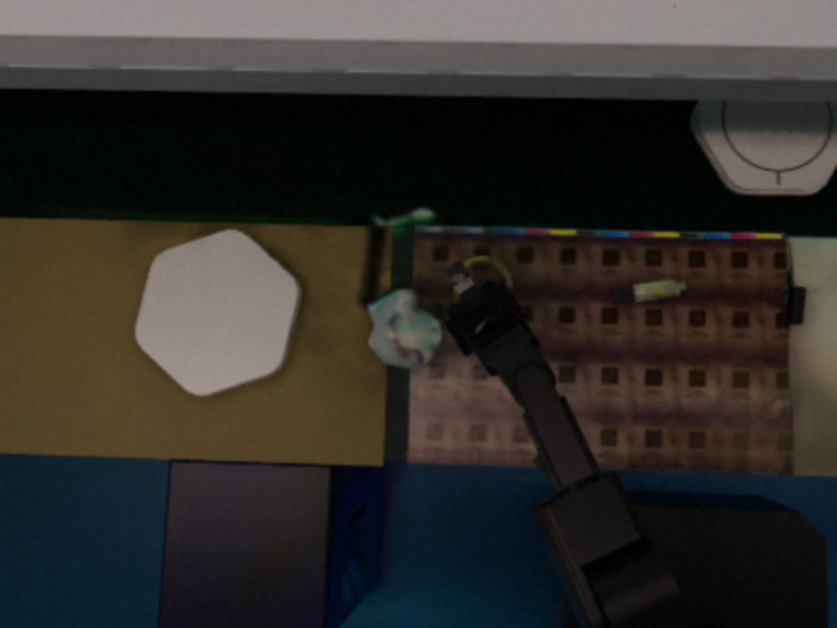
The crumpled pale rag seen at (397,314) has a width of 0.102 metres.
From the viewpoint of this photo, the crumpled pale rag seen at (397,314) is 0.950 metres away.
